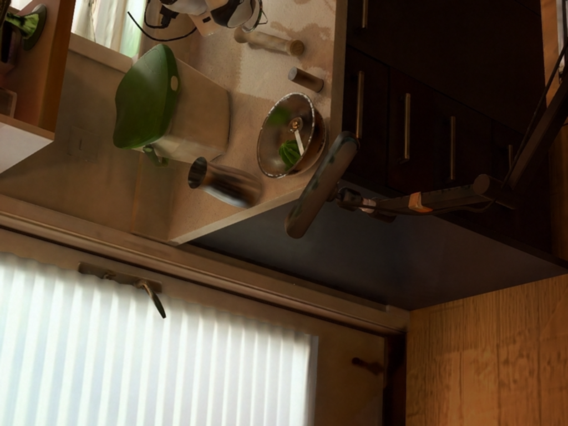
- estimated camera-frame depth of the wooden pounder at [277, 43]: 2.38m
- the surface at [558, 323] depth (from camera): 2.68m
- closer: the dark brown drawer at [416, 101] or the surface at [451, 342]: the dark brown drawer at [416, 101]
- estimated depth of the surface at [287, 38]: 2.42m
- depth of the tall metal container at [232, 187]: 2.27m
